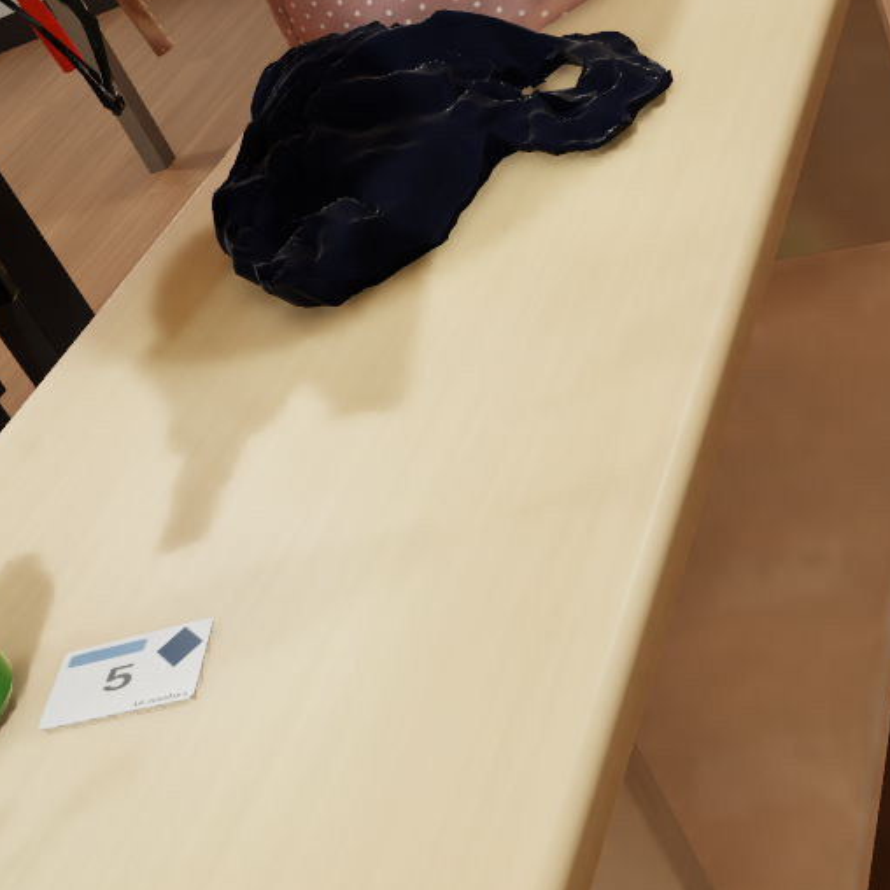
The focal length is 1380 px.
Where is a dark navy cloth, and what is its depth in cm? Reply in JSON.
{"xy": [396, 127], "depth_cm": 91.3}
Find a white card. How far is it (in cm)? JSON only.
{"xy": [151, 678], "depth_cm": 62.4}
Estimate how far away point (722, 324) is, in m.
0.636
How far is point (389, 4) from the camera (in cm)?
105.3
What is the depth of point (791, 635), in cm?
88.3
